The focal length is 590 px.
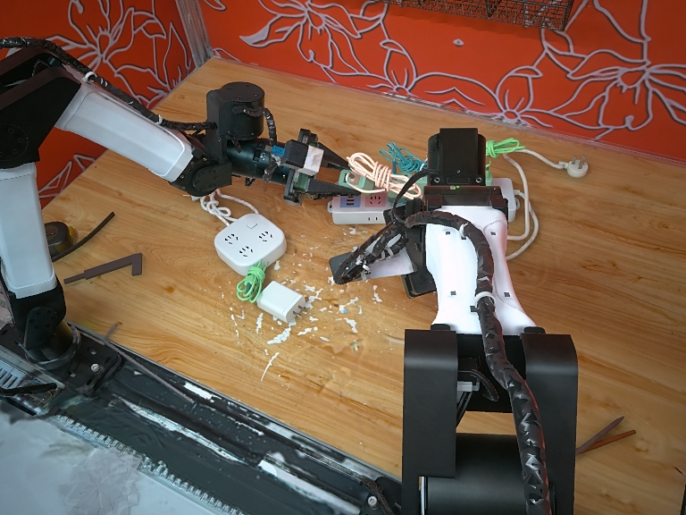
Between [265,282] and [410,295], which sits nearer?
[410,295]

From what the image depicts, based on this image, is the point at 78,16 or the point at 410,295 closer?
the point at 410,295

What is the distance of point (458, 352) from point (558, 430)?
0.065 metres

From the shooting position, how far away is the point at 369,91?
1.285 m

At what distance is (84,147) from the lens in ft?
3.957

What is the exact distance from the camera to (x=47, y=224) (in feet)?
3.336

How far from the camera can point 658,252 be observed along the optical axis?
2.986ft

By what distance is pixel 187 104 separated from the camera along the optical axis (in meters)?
1.271

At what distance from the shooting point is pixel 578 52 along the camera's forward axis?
1009 millimetres

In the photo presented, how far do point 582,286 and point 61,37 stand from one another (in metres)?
1.000

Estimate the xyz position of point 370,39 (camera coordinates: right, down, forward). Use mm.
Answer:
(55, -436, 1185)

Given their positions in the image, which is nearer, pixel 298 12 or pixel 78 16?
pixel 78 16

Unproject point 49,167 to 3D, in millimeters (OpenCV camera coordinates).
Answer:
(-567, -174, 1143)

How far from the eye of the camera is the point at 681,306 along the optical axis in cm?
84.6

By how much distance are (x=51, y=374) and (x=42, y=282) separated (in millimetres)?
162

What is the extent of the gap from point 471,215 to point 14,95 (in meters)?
0.466

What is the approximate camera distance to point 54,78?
0.595 meters
